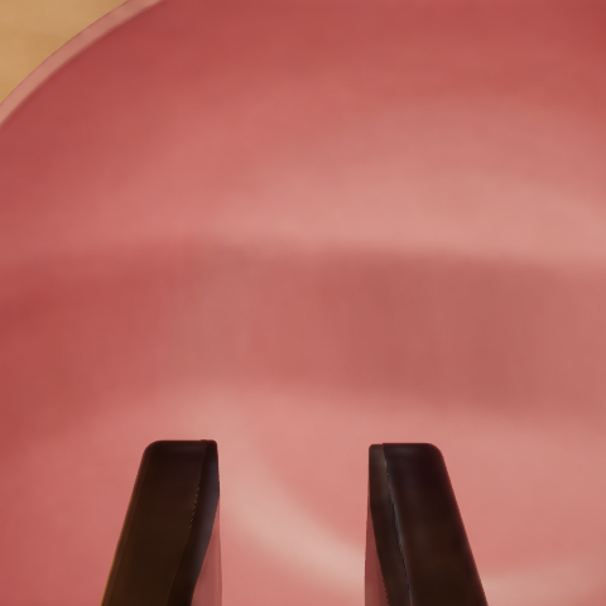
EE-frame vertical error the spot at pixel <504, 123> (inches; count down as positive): -1.0
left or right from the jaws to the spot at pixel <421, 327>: right
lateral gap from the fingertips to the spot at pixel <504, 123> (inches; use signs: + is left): -1.5
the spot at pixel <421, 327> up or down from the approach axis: down
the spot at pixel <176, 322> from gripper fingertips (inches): 3.7
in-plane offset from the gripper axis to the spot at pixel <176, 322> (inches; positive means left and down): [0.9, 0.6]
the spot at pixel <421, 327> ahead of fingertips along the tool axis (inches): 3.4
